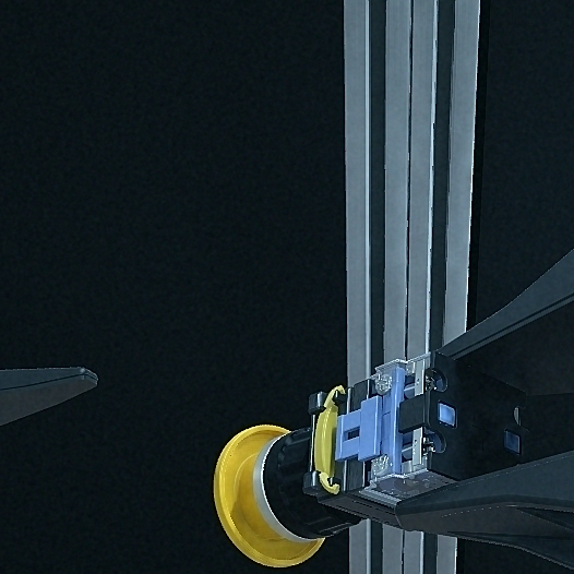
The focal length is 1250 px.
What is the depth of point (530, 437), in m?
1.207
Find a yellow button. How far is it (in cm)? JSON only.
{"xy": [419, 401], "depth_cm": 27.5}
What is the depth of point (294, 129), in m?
1.054
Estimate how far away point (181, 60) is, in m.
1.027
